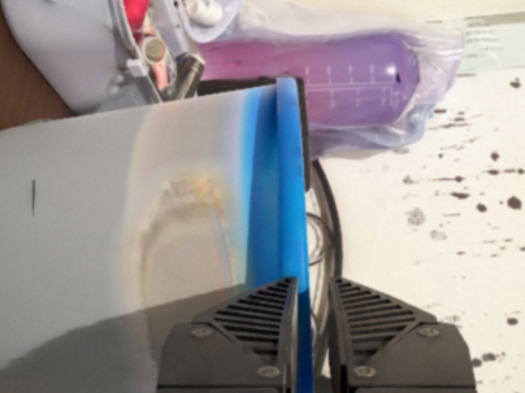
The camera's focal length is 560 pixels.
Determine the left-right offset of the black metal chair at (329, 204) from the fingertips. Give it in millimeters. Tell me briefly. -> 22 millimeters right, roughly.
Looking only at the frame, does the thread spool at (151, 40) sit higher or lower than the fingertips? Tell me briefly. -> The thread spool at (151, 40) is higher in the frame.
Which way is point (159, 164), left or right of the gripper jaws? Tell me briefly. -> Left, no doubt.
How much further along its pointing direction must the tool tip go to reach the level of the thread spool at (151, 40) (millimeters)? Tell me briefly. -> 175 millimeters.
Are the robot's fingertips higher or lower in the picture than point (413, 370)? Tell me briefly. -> In the picture, the robot's fingertips appear higher than point (413, 370).
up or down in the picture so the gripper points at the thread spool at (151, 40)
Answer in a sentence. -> Shift up, then it points at the thread spool at (151, 40).
